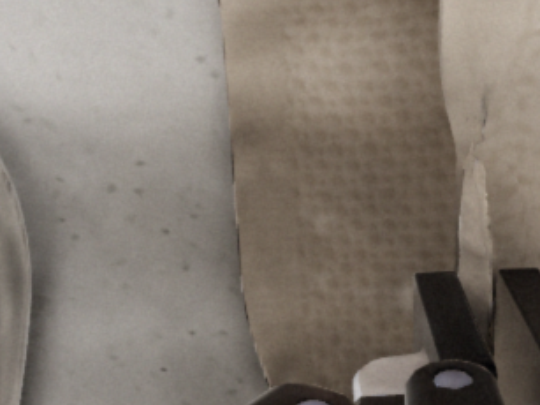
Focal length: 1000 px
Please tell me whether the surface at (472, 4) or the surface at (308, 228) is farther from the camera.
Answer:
the surface at (308, 228)
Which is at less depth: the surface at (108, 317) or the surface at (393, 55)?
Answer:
the surface at (393, 55)
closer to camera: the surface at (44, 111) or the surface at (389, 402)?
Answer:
the surface at (389, 402)
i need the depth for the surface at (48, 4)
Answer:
24.9 centimeters
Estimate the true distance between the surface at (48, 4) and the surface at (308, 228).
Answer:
8.4 centimeters
